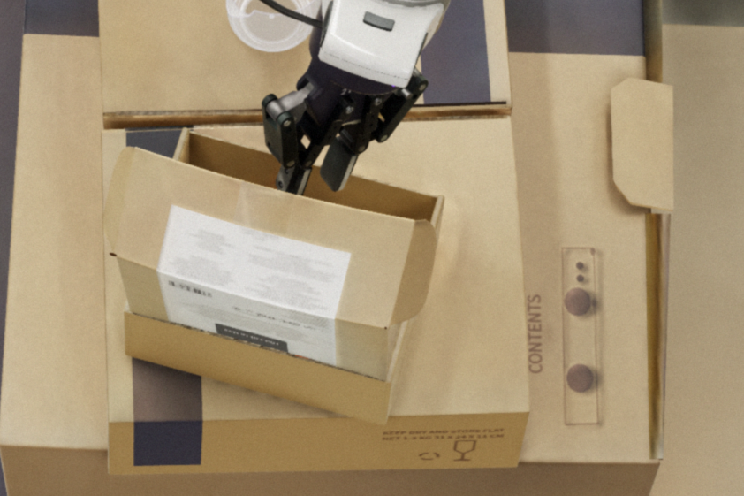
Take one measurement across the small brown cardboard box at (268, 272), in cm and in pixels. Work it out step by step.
True size ≈ 22.3 cm
Edge pixels: (103, 228), (418, 312)
Size in the image = √((418 - 103)² + (312 - 228)²) = 326 px
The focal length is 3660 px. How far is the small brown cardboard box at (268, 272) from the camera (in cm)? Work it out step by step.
Depth = focal length × true size / size in the image = 3660 × 22.3 / 326 = 250.4 cm
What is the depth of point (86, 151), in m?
2.917
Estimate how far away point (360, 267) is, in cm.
247.2
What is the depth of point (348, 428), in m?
2.730
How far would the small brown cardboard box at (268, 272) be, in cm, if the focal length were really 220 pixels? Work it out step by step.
Depth = focal length × true size / size in the image = 220 × 22.3 / 326 = 15.0 cm
